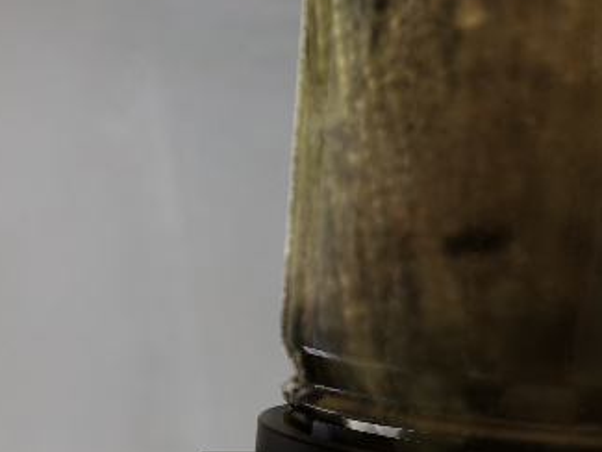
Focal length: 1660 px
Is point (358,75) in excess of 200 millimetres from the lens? No.
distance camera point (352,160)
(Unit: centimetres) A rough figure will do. 14 centimetres.
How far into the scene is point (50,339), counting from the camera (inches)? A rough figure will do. 51 inches.
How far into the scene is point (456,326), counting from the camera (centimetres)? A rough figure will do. 14 centimetres.
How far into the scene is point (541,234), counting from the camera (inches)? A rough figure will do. 5 inches.
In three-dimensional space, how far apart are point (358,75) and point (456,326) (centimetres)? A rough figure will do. 2 centimetres.
